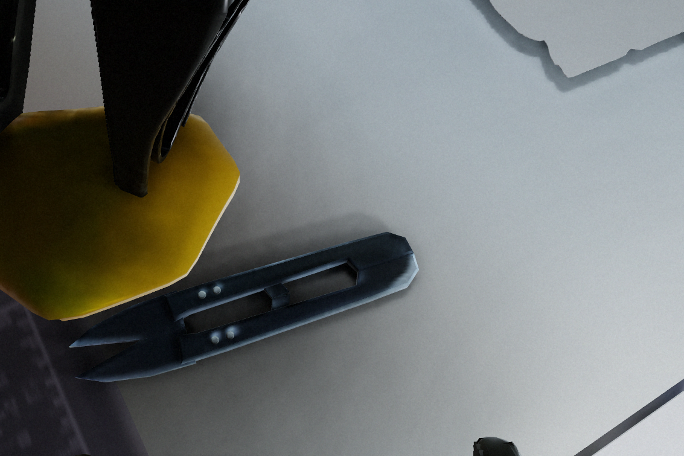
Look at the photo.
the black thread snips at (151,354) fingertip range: 128 millimetres
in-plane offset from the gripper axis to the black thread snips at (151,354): Left by 41 millimetres, then down by 73 millimetres
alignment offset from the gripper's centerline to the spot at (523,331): Right by 82 millimetres, then down by 78 millimetres
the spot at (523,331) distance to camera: 230 millimetres
